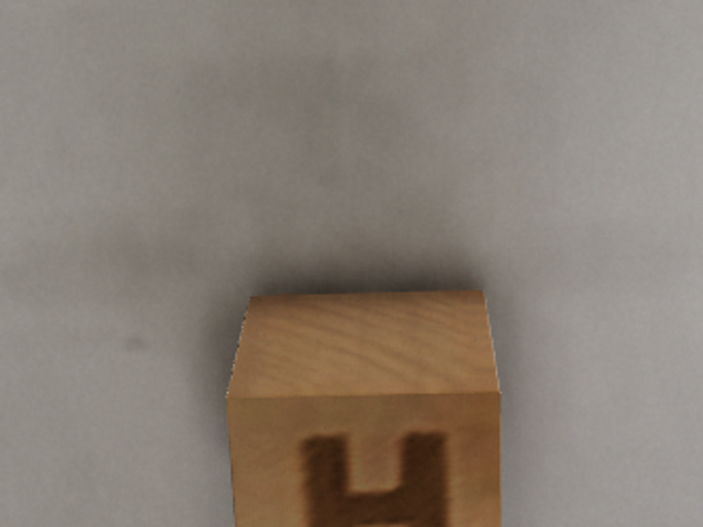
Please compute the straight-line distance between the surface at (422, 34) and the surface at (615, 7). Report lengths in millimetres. The distance is about 23 millimeters.
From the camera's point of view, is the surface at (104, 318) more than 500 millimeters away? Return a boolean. false
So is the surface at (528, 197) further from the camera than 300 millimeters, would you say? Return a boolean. false
